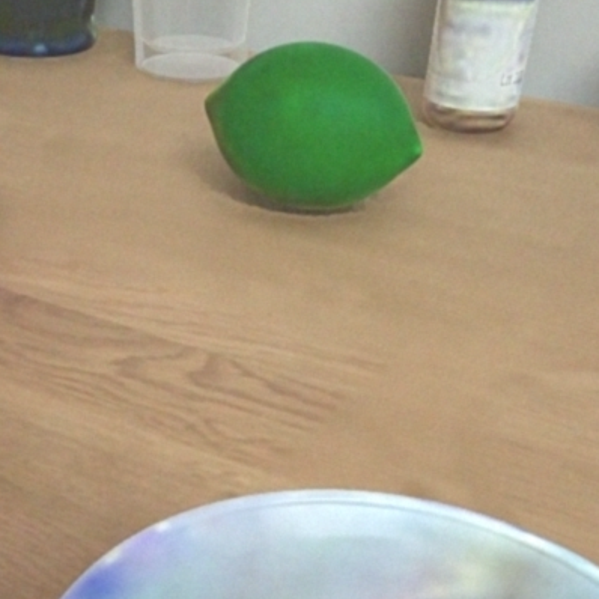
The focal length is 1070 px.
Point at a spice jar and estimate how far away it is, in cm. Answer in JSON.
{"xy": [465, 98], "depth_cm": 54.3}
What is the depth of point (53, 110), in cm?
58.0
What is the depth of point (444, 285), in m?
0.405
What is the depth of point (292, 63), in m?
0.426
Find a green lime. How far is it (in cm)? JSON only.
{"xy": [304, 91], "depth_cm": 42.0}
